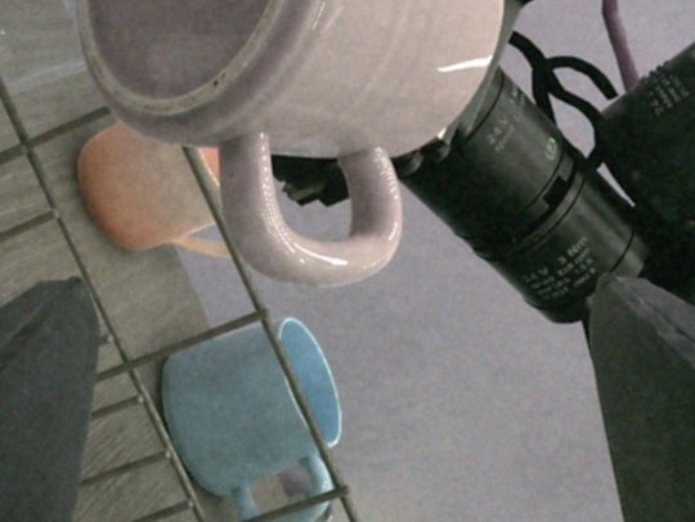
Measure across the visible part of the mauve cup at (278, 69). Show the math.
Physical size ≈ 11.4 cm
Edge pixels: (87, 69), (487, 69)
Size in pixels = 487 - 87 = 400 px
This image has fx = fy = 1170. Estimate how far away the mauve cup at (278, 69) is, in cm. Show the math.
Distance from the camera = focal length * physical size / size in pixels = 1170 * 11.4 / 400 = 33.3 cm
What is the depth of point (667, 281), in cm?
46.0
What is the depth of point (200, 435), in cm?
74.0
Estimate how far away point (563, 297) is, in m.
0.45
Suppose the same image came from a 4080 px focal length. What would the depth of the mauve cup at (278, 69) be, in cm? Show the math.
Distance from the camera = focal length * physical size / size in pixels = 4080 * 11.4 / 400 = 116.3 cm
